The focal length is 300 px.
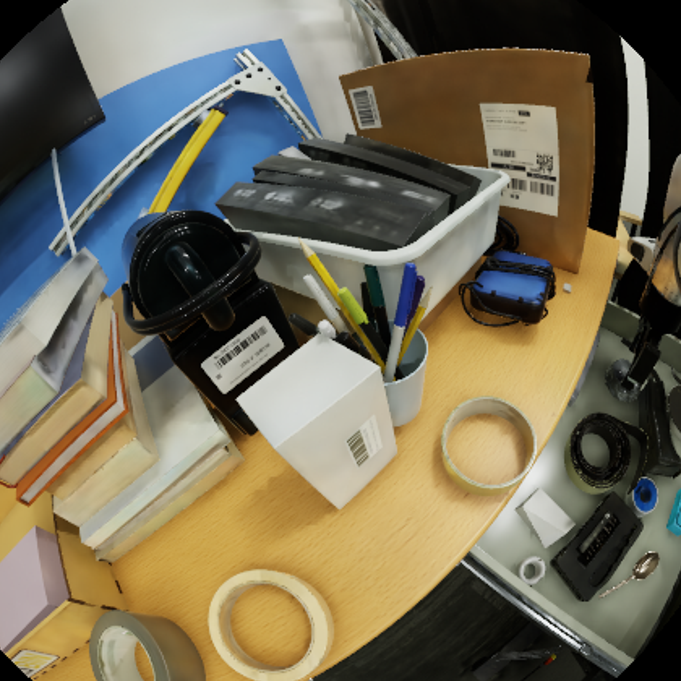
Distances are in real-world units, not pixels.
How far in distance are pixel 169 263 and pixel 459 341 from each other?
0.297m

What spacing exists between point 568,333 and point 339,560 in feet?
1.120

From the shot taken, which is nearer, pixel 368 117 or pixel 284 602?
pixel 284 602

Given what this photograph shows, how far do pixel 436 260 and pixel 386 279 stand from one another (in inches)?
2.20

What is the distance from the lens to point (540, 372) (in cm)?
26.7

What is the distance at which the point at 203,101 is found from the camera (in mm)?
502

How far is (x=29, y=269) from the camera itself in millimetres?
419

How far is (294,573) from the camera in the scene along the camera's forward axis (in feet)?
0.627

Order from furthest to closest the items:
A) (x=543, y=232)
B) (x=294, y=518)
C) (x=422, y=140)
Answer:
(x=422, y=140) → (x=543, y=232) → (x=294, y=518)

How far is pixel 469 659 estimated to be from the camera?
0.531m

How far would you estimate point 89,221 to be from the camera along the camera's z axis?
1.608 feet

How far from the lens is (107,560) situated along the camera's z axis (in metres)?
0.197

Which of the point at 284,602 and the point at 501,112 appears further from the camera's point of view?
the point at 501,112

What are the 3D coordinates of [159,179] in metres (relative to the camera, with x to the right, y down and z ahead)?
(-0.429, -0.400, 0.564)

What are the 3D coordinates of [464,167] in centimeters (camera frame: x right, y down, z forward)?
(16.7, -23.0, 33.3)

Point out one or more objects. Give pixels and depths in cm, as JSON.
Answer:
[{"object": "thick book", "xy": [4, 412], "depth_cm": 12.1}, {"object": "black machine", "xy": [164, 271], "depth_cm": 18.6}, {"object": "white box", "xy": [329, 385], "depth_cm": 16.5}, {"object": "grey duct tape roll", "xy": [161, 639], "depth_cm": 11.9}]

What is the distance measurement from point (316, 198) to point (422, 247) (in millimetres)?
125

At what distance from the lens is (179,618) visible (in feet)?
0.530
